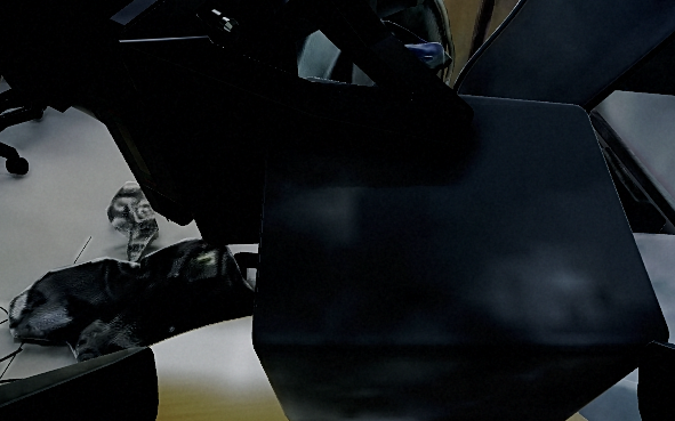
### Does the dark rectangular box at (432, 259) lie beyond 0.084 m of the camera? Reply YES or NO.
YES.

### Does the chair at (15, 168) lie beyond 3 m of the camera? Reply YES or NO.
NO.

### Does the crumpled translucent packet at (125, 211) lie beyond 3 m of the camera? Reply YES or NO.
NO.

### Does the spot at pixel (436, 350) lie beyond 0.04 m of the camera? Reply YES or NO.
YES.

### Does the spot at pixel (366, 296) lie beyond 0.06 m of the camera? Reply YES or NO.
YES.

